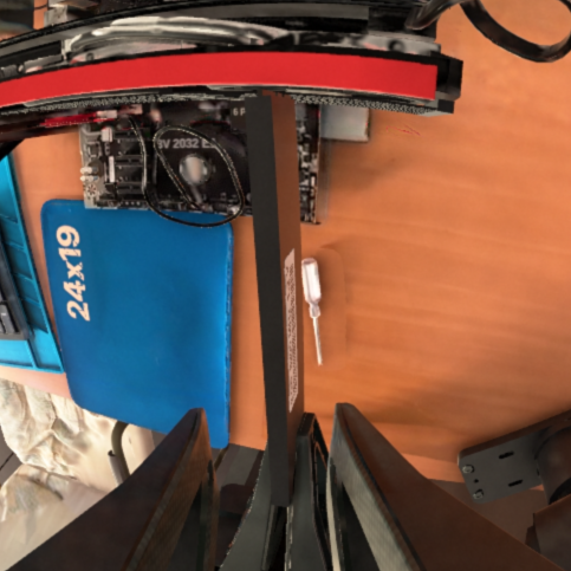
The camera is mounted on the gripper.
Between pixel (95,131) and the black ram module @ (272,181), the nearer to the camera turns out to be the black ram module @ (272,181).
Pixel (194,430) has a depth from the camera of 8.1 cm.
Taking depth into account, pixel (95,131) and pixel (193,544) are 31.6 cm apart.
Measured point to point, the black ram module @ (272,181) and pixel (194,430) are 5.8 cm apart.
Pixel (176,485) and pixel (59,245) differ in depth, and the closer of them is pixel (176,485).
For pixel (193,544) versus pixel (106,168), closer to the camera is pixel (193,544).
From the lens, pixel (2,281) is about 38.0 cm away.
Pixel (176,485) lies at a distance from pixel (2,281) of about 42.1 cm.
